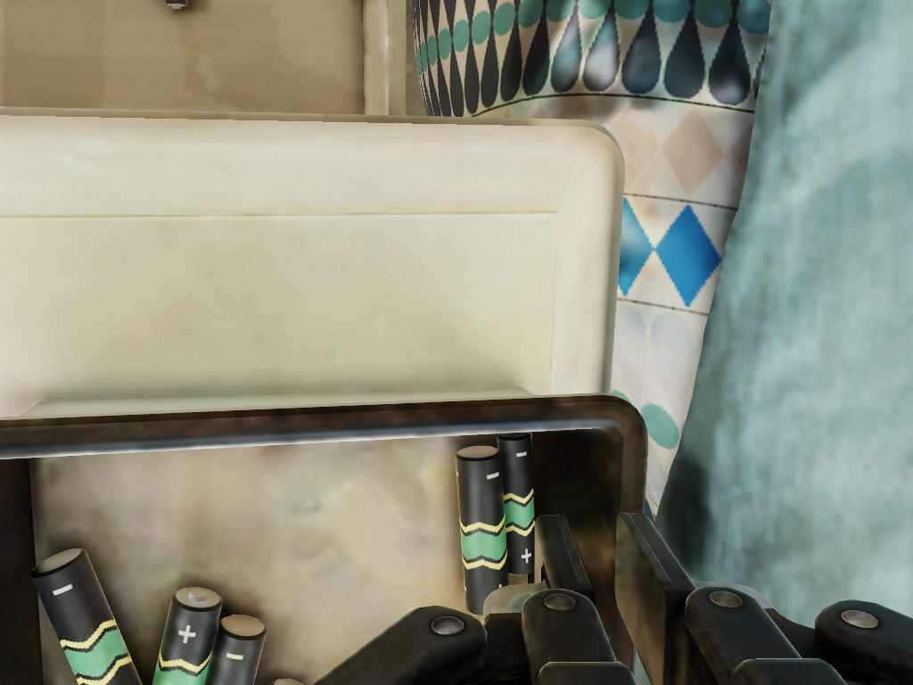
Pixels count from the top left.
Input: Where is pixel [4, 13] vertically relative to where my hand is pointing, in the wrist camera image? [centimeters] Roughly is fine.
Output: up by 16
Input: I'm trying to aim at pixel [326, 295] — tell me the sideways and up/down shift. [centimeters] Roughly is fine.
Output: left by 7, then up by 5
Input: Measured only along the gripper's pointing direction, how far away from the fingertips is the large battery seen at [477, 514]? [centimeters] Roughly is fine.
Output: 4
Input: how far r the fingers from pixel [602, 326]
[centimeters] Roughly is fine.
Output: 11
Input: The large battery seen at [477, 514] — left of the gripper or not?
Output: yes
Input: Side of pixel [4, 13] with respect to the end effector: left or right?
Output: left
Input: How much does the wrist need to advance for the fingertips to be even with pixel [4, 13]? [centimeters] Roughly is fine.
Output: 19
